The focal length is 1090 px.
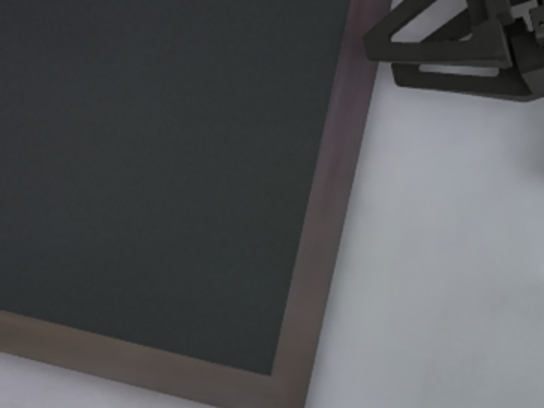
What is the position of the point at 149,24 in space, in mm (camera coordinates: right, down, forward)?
(-76, -110, 669)

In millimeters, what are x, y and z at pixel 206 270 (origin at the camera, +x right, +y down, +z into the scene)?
(-40, 41, 664)

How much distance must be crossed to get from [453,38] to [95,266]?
25.3 centimetres

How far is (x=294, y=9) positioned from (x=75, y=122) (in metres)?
0.151

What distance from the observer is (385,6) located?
26.51 inches

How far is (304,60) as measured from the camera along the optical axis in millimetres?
671

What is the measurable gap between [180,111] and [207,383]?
6.54 inches

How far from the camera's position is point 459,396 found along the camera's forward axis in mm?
680

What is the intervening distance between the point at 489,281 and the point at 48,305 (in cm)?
27.2

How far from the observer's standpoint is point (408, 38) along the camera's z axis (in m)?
0.686

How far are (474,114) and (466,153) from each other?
25 mm

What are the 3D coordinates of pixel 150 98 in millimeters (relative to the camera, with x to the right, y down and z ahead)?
(-74, -65, 667)

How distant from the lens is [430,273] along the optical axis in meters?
0.682

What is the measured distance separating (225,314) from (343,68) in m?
0.167

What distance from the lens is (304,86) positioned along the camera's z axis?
671 millimetres

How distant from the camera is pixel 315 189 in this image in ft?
2.190

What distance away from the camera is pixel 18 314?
0.659 meters

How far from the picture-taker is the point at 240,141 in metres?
0.668
